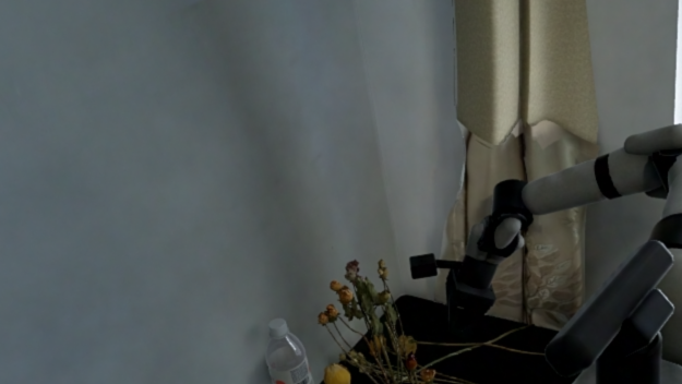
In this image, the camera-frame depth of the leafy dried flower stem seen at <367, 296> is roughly 102 centimetres.
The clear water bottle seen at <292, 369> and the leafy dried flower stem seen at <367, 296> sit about 32 centimetres from each other.
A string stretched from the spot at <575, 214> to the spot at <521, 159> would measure 14 centimetres.
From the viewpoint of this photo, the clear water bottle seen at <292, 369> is 128 centimetres away.
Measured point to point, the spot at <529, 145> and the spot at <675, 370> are 54 centimetres apart.
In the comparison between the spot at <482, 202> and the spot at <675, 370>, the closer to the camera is the spot at <675, 370>.
